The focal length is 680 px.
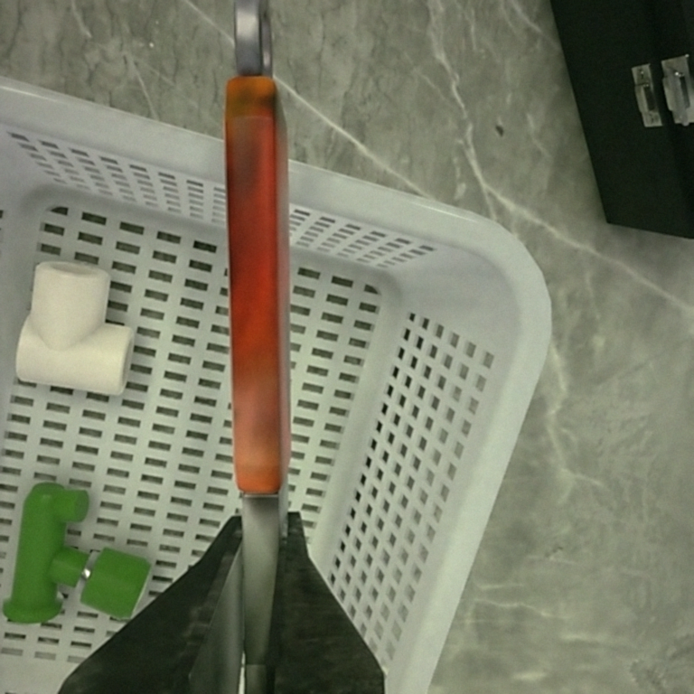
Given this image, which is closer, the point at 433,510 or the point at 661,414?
the point at 433,510

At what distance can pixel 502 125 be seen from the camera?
35.4cm

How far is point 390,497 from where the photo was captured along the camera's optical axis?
1.132 feet

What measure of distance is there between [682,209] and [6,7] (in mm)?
315

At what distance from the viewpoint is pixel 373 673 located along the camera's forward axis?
13.2 cm

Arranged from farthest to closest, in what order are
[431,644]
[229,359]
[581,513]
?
[581,513], [229,359], [431,644]

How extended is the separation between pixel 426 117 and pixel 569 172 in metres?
0.084

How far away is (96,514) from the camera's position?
1.231 ft

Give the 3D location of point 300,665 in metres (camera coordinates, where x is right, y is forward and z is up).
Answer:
(-0.009, 0.135, -0.063)

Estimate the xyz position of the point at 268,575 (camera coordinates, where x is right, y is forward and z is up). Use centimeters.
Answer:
(-2.1, 18.0, -6.0)

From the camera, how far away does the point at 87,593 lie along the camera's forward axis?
1.159 ft

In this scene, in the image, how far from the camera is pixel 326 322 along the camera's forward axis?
0.364m

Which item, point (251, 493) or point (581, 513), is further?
point (581, 513)

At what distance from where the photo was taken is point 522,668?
45.1 centimetres

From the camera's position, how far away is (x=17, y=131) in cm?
23.5

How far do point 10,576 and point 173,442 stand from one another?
0.391 ft

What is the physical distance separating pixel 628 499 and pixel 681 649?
0.129m
